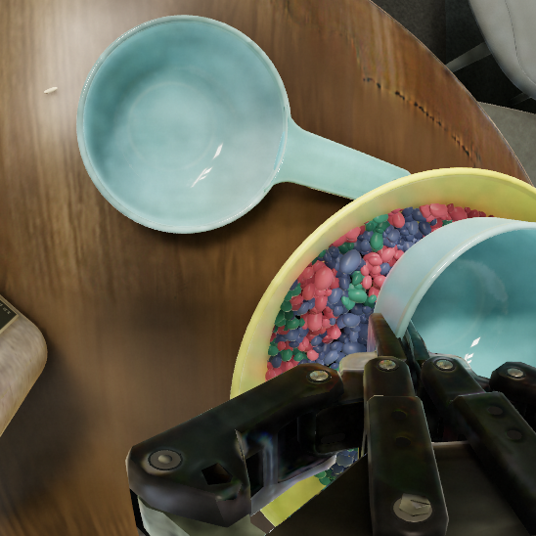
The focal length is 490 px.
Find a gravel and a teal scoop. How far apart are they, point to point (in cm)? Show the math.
Gravel: pixel (338, 291), depth ~ 19.7 cm
Teal scoop: pixel (211, 119), depth ~ 20.6 cm
Offset in the image plane ~ 9.1 cm
Depth offset = 20.6 - 19.7 = 0.9 cm
Straight-line distance = sqrt(offset in the image plane**2 + depth offset**2) = sqrt(9.1**2 + 0.9**2) = 9.1 cm
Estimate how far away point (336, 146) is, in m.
0.20
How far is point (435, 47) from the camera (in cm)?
139.1
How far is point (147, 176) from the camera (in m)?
0.20
